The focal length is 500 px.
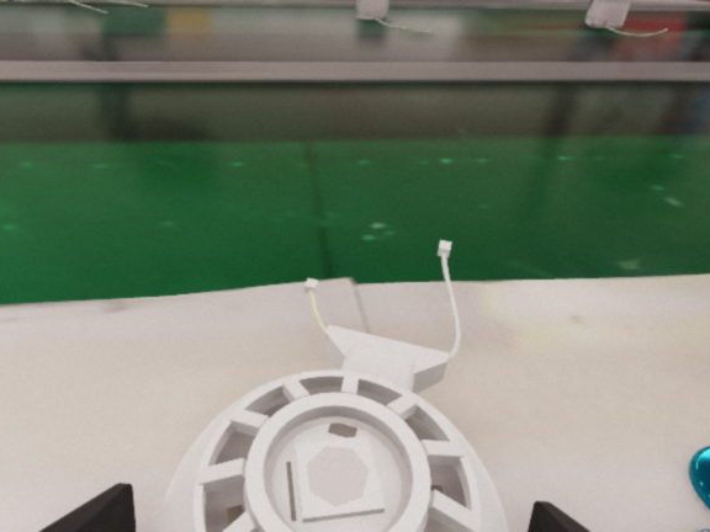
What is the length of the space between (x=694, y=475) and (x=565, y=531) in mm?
77

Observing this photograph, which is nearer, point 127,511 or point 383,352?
point 127,511

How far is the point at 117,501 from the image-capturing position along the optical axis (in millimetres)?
95

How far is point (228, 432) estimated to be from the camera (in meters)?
0.087

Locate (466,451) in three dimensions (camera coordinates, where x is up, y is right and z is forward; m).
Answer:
(-0.032, 0.019, 0.087)

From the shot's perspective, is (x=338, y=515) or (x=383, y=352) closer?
(x=338, y=515)

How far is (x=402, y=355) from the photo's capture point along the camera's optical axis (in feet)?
0.422

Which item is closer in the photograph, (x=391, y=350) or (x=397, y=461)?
(x=397, y=461)

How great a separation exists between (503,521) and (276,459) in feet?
0.129

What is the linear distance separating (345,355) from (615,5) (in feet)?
2.355

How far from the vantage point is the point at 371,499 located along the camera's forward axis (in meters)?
0.076

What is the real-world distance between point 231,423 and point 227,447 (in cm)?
1.2

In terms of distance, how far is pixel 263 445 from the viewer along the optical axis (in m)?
0.080

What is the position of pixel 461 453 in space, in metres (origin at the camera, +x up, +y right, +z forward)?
(-0.032, 0.018, 0.086)

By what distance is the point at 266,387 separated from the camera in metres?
0.094

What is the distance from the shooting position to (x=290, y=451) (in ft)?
0.272

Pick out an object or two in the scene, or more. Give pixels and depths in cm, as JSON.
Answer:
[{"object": "white housing", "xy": [343, 437], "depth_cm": 8.6}]

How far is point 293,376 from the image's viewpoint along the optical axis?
9.6 centimetres
